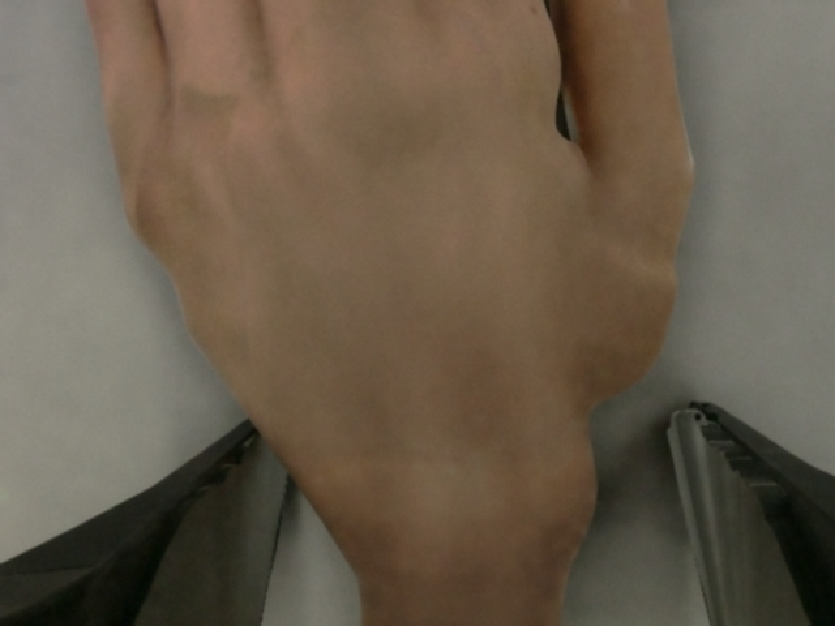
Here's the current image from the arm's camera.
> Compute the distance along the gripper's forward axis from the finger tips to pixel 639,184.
Something like 13 millimetres.
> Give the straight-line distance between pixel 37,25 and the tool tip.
My estimate: 104 millimetres.
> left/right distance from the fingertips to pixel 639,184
For pixel 639,184: 25 millimetres to the right.
